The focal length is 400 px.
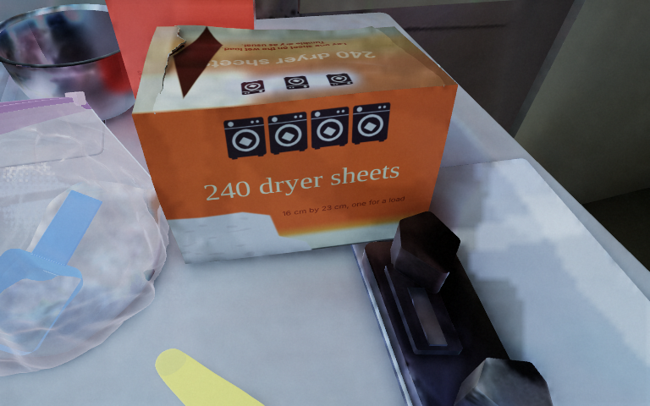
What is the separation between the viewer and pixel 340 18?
0.592m

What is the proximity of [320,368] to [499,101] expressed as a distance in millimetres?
1067

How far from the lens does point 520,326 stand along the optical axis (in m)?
0.266

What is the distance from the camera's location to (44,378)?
227 millimetres

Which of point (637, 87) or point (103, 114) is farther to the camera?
point (637, 87)

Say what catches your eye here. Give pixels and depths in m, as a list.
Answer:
- orange box [360, 117]: 0.223 m
- black holder [459, 353]: 0.234 m

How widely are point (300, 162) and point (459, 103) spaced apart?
28.9cm

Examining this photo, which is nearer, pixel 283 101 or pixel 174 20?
pixel 283 101

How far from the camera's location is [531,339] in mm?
260

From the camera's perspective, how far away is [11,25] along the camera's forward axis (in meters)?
0.361

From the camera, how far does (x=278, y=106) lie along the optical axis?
0.208 meters

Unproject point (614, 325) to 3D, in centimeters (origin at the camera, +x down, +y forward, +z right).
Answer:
(8.3, 27.1, 19.6)

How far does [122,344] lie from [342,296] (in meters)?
0.141

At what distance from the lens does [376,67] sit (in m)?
0.232

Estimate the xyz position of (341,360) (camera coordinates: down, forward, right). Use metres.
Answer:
(0.097, 0.247, 0.010)

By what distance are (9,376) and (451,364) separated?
0.820 ft

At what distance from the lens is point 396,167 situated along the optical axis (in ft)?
0.835
